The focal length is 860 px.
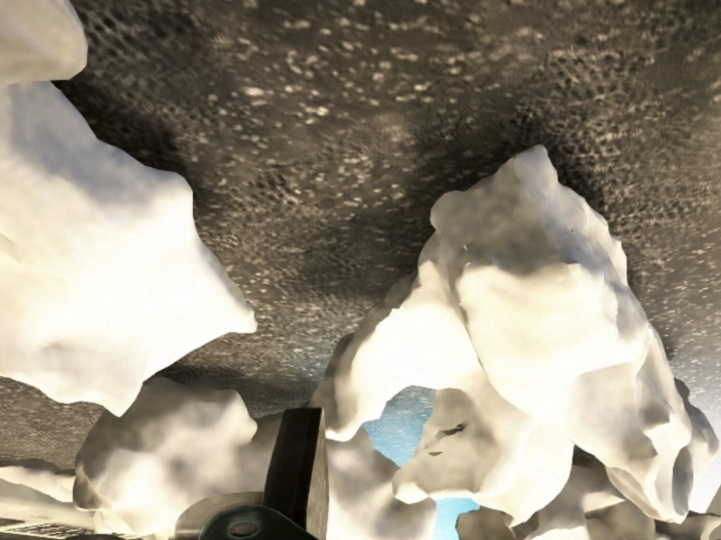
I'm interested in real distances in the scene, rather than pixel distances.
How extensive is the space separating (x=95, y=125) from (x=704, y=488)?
0.535m

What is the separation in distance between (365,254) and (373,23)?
9.5cm

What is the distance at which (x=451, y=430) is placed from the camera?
24.0 cm

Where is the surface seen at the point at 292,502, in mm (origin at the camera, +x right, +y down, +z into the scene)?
(-9, 33, 120)

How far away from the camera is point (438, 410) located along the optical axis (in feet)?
0.822

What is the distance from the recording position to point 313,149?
0.189 meters

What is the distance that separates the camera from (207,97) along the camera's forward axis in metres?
0.171

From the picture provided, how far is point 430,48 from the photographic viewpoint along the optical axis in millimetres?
159

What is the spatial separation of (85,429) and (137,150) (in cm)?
25.4

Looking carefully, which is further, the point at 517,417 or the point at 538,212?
the point at 517,417

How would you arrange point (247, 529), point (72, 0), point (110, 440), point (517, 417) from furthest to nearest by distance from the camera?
point (110, 440), point (517, 417), point (72, 0), point (247, 529)

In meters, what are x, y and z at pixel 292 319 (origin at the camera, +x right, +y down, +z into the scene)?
(-0.022, 0.016, 0.282)

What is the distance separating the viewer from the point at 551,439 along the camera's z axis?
260 mm

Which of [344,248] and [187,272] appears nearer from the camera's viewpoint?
[187,272]

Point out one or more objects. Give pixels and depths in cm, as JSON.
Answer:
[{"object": "white crumpled paper", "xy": [528, 253], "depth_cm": 16.6}]

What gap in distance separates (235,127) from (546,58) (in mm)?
64

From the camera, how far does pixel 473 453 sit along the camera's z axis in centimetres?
22.7

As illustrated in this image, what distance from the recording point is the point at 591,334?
167mm
